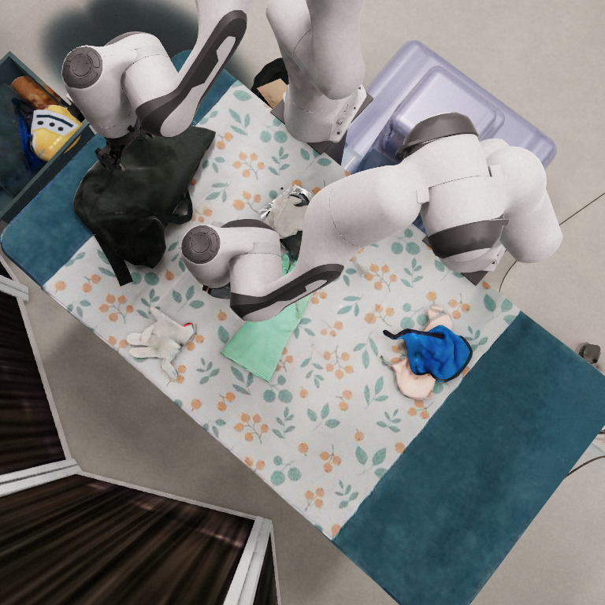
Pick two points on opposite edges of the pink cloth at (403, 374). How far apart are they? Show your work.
Actual span ≈ 14.9 cm
Edges: (381, 355), (430, 396)
Span in pixels = √((430 - 381)² + (396 - 355)²) = 64 px
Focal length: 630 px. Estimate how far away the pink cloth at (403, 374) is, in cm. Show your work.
Depth = focal length · actual span / span in pixels = 630 · 14.9 / 64 = 146.7 cm
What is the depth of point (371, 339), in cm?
149.4
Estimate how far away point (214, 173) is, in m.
1.557
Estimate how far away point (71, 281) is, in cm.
150.9
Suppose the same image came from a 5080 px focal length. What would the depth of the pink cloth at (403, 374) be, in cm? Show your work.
Depth = focal length · actual span / span in pixels = 5080 · 14.9 / 64 = 1182.7 cm
